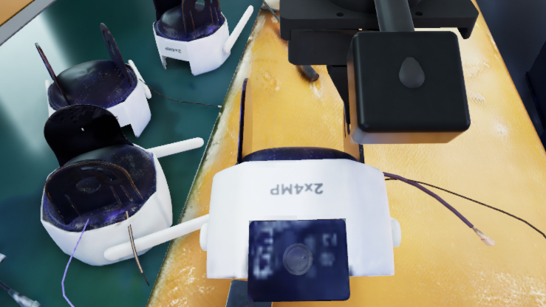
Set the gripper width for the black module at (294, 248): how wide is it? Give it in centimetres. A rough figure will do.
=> 5 centimeters.
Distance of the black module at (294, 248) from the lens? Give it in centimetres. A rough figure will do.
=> 21 centimeters.
